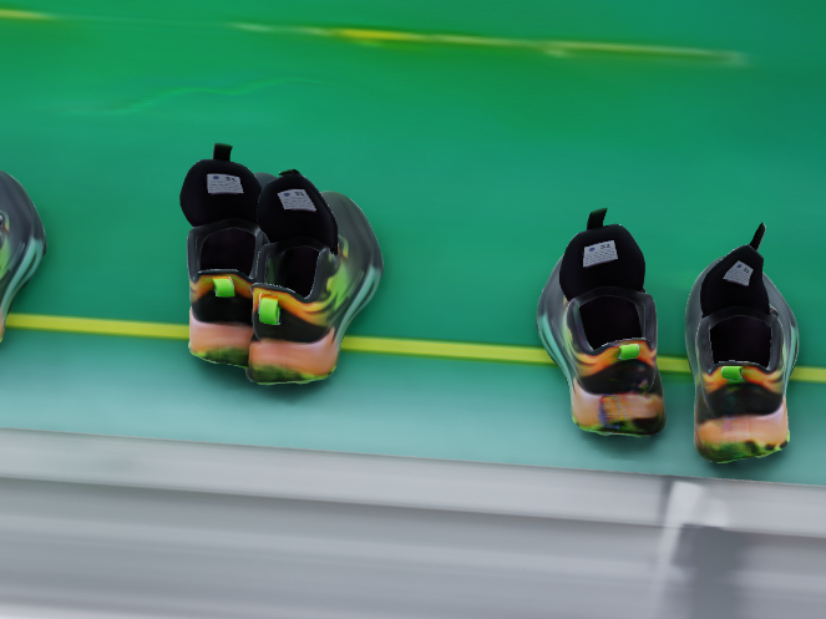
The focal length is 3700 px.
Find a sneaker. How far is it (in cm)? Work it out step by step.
Pixel: (586, 309)
Endpoints: (587, 221), (607, 435)
Apparent size = √((607 − 587)² + (435 − 221)²) = 215 px
Actual size ≈ 18.9 cm
Distance from the camera = focal length × actual size / apparent size = 3700 × 18.9 / 215 = 325.3 cm
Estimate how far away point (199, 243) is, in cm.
338.7
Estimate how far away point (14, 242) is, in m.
3.440
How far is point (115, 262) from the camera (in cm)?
349.1
